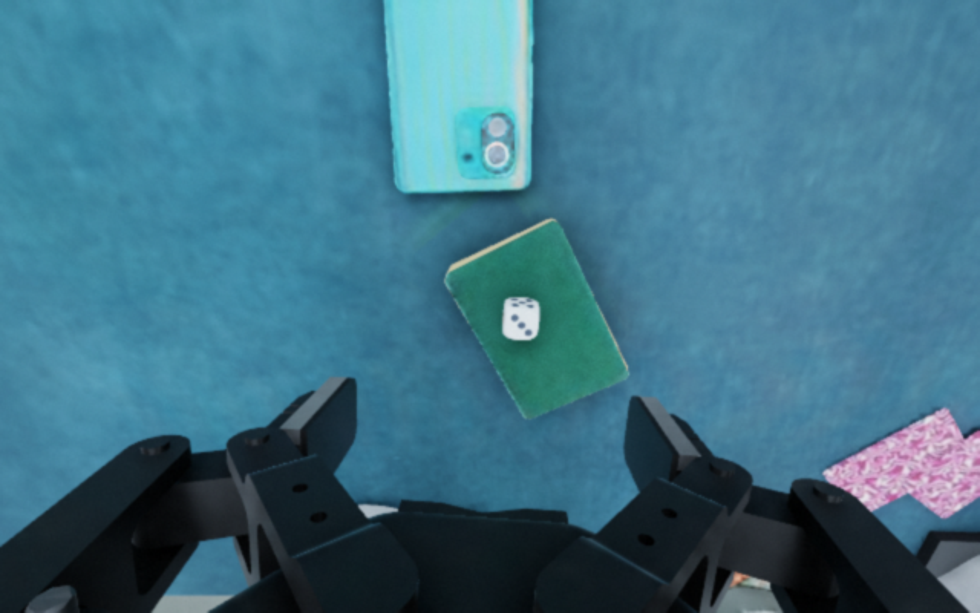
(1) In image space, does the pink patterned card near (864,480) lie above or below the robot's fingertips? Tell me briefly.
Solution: The pink patterned card near (864,480) appears below the robot's fingertips in the image.
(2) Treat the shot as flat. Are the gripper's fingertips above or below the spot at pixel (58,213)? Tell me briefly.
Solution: The gripper's fingertips appear below the spot at pixel (58,213) in the shot.
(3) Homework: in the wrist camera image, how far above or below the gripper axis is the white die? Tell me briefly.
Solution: 6mm up relative to the gripper axis.
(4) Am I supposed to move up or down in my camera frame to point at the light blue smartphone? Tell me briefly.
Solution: Head up to aim at the light blue smartphone.
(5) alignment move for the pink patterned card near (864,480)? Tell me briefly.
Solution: 257mm to the right and 126mm down to line up with the pink patterned card near (864,480).
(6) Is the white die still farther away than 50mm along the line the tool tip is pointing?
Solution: Yes
